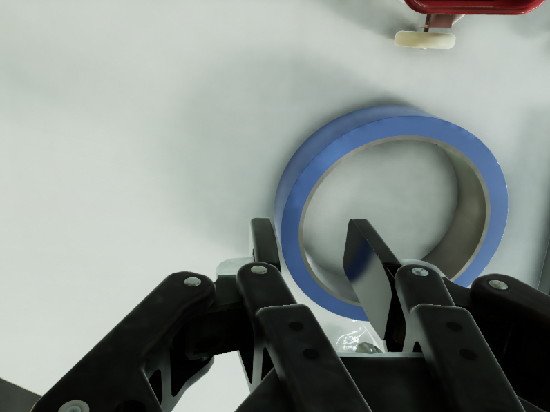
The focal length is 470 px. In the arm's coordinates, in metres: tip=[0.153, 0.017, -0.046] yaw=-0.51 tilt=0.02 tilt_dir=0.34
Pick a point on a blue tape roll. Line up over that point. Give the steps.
Blue tape roll: pixel (477, 206)
Spot straight below the gripper: (297, 218)
Error right in the image: about 0.078 m
Error up in the image: about 0.002 m
Image right, in the arm's axes = (cos(yaw), sin(yaw)) = (cos(-0.51), sin(-0.51)) = (0.873, -0.488)
Image up, in the arm's axes = (-sin(yaw), cos(yaw)) = (0.488, 0.873)
Move = error right * image right + error up * image up = 0.078 * (0.873, -0.488) + 0.002 * (0.488, 0.873) = (0.069, -0.036) m
New position = tip + move = (0.153, 0.017) + (0.069, -0.036) = (0.222, -0.019) m
Length of the move = sqrt(0.069^2 + (-0.036)^2) = 0.078 m
Lined up already (within 0.02 m)? 0.078 >= 0.02, so no
